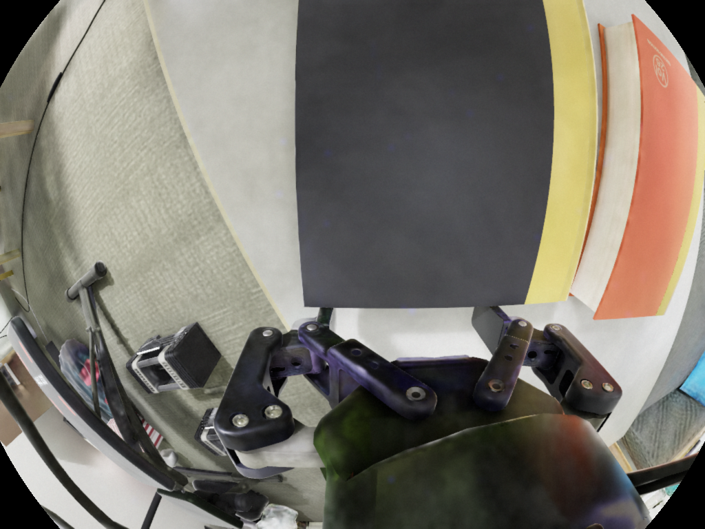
Measured from the camera, is the surface at x=299, y=402 farther than the surface at x=569, y=289? Reply YES or NO.
Answer: YES
Depth to the surface at x=385, y=246, please.
Answer: Its depth is about 12.0 centimeters.
Assess if the surface at x=425, y=110 is at a larger distance from the camera than the surface at x=169, y=237. Reply YES or NO.
Answer: NO
From this vantage point, how far off is the surface at x=60, y=203?
Answer: Depth: 58.1 centimeters.
Could you estimate how far the surface at x=105, y=246 is from the camera?
Answer: The surface at x=105, y=246 sits about 64.8 centimeters away.
I'd like to know the distance between the surface at x=385, y=246 and the surface at x=169, y=237.
Answer: ~74.0 centimeters
